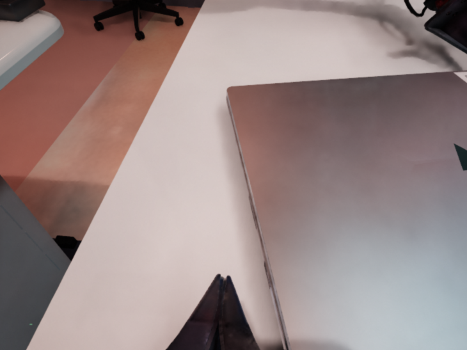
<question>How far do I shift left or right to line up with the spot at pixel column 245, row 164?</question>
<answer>0.8 centimeters to the right</answer>
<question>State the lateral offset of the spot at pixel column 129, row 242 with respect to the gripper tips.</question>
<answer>6.3 centimeters to the left</answer>
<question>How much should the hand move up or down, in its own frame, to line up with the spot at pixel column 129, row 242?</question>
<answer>2.3 centimeters down</answer>
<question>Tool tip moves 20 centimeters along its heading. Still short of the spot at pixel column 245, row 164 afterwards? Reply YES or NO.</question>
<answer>NO</answer>
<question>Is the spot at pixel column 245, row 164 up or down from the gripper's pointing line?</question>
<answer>up</answer>
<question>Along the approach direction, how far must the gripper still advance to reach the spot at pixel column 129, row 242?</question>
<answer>5.5 centimeters</answer>
